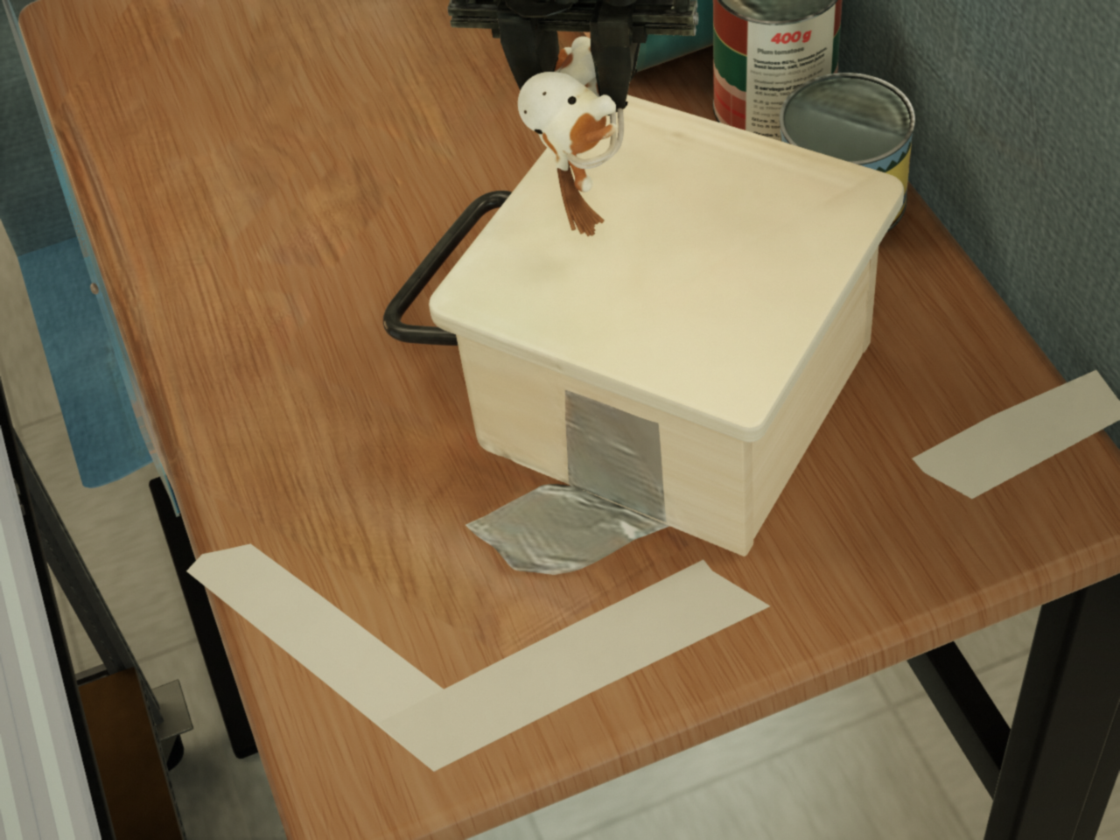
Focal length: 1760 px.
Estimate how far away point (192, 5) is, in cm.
101.1
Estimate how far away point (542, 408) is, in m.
0.741
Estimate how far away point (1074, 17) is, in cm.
71.3
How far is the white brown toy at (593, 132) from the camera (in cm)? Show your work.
Real size ~ 3.2 cm
Opposite edges: (551, 151), (623, 119)
Size in pixels = sqrt((623 - 551)**2 + (151 - 119)**2) = 79 px
Depth = focal length * real size / size in pixels = 1760 * 3.2 / 79 = 71.3 cm
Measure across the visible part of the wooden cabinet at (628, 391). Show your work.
Real size ~ 20.3 cm
Opposite edges: (574, 571), (711, 120)
Size in pixels = sqrt((711 - 574)**2 + (571 - 120)**2) = 471 px
